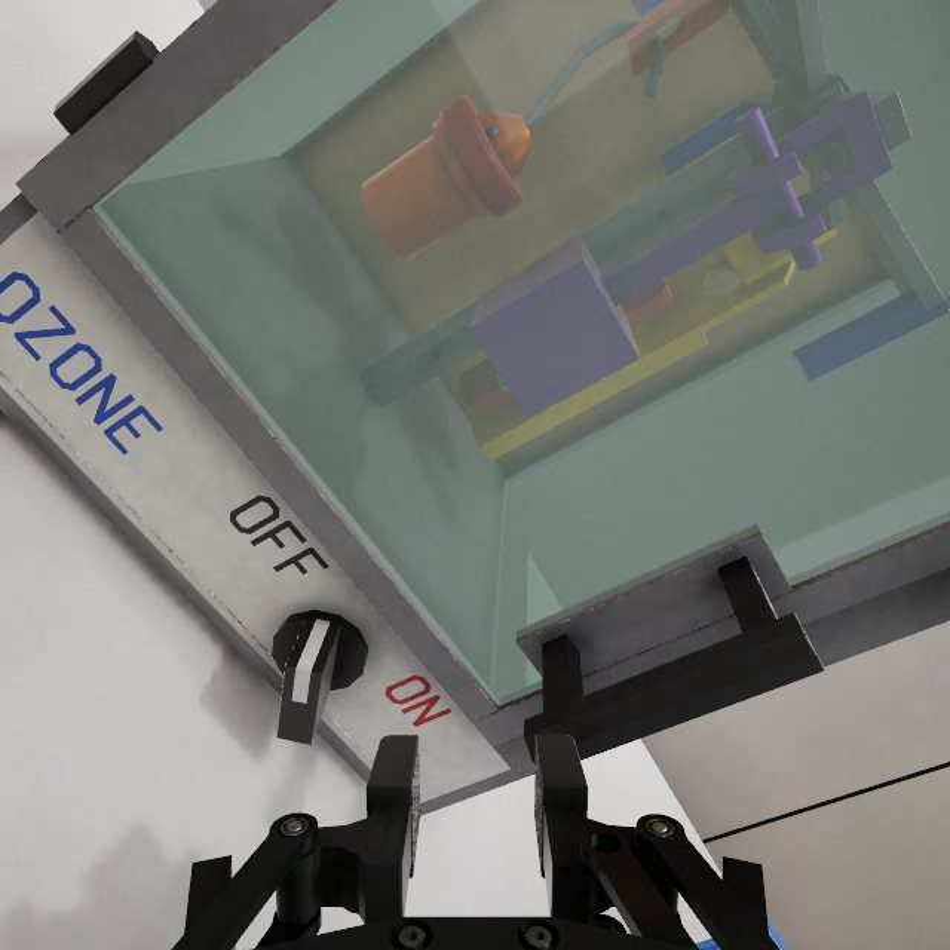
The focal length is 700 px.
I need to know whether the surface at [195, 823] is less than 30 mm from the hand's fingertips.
no
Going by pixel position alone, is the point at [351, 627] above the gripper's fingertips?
yes
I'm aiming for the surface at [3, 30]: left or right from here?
left
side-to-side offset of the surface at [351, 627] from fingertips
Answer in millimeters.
left: 37
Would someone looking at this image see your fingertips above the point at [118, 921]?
yes
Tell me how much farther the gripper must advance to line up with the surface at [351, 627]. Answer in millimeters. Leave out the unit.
66
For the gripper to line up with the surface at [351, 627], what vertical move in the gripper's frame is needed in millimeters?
up: 7
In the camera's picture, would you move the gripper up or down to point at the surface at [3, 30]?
up
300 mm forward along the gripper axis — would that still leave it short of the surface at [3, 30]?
no
